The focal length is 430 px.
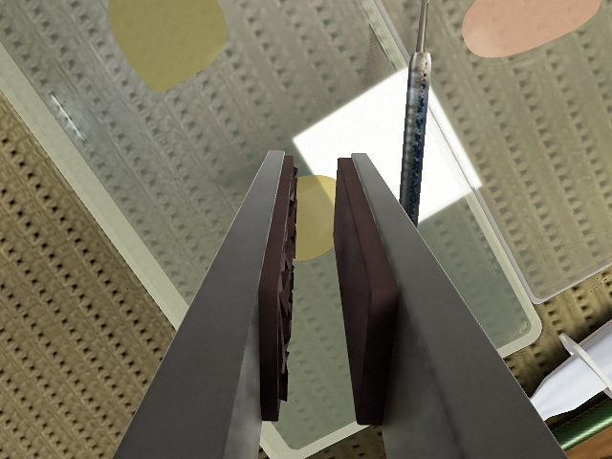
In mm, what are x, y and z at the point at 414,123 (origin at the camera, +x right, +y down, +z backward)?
(29, -28, -114)

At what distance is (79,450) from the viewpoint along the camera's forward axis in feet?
0.491

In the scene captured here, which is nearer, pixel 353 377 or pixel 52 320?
pixel 353 377

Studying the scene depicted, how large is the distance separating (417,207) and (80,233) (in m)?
0.102

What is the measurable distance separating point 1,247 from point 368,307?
0.134 meters

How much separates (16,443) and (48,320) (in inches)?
1.93

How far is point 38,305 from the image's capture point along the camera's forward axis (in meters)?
0.137

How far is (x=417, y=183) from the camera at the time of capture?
11.7cm

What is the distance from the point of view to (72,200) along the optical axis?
130 millimetres

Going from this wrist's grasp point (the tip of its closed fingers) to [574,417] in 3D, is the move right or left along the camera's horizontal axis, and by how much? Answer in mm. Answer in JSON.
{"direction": "right", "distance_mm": 90}

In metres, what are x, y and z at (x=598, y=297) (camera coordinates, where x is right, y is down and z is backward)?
(0.094, 0.022, -0.137)

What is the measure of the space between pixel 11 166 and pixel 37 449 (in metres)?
0.099

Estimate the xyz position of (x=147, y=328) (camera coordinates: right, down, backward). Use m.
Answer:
(-0.052, 0.032, -0.139)

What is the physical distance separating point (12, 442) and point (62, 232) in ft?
0.261

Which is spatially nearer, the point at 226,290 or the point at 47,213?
the point at 226,290

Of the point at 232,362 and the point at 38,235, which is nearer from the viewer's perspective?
the point at 232,362

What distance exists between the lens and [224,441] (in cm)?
2.7

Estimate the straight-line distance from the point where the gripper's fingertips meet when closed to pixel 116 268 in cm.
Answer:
7.5

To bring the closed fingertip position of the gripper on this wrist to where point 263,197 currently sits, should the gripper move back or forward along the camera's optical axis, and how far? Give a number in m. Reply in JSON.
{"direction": "back", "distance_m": 0.031}

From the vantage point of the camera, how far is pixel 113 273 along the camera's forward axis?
0.443 feet

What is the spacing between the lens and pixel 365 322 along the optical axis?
4.6cm

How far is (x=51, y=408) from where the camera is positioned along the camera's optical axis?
0.478 ft

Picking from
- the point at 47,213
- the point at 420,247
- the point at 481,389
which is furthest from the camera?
the point at 47,213

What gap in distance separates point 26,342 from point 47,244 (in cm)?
3.5

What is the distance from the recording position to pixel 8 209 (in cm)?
13.0

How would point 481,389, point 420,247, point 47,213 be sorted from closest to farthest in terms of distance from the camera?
point 481,389, point 420,247, point 47,213

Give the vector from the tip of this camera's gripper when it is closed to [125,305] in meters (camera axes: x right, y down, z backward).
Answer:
(-0.060, 0.032, -0.041)
